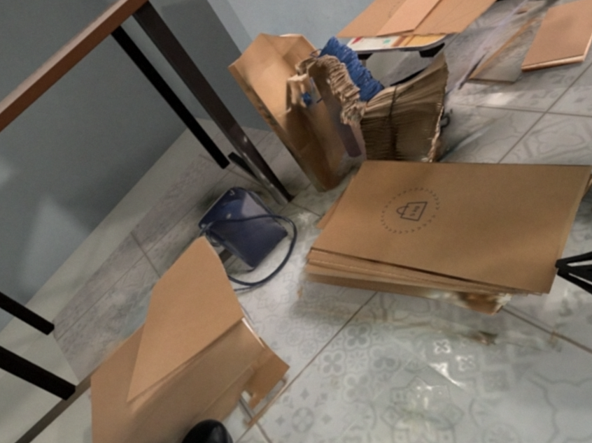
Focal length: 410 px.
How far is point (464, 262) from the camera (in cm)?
78.4
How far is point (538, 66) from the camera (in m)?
1.10
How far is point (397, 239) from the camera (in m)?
0.91
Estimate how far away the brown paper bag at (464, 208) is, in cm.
89.1
